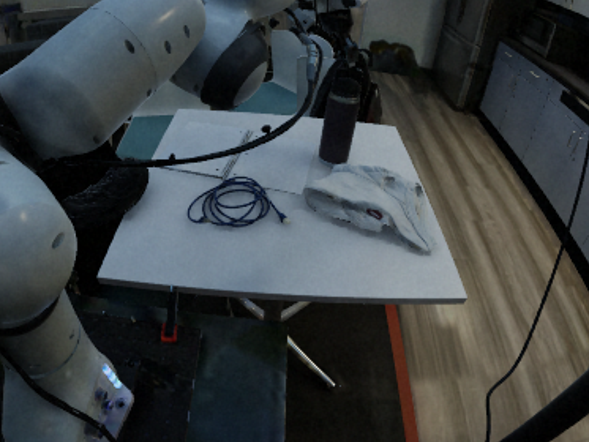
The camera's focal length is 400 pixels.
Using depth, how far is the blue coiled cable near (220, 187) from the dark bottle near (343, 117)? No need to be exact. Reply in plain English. ~0.35 m
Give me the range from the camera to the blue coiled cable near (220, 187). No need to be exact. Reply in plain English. The blue coiled cable near (220, 187) sits about 0.95 m away.
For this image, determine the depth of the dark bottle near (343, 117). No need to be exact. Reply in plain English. Approximately 0.99 m.
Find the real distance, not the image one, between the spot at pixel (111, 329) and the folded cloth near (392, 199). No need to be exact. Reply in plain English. Around 0.66 m, point to point.
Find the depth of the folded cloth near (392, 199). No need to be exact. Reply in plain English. 0.91 m, roughly.
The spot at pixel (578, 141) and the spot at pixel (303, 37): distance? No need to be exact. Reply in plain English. It comes to 2.21 m.
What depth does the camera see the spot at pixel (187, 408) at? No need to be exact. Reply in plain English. Close to 0.51 m.
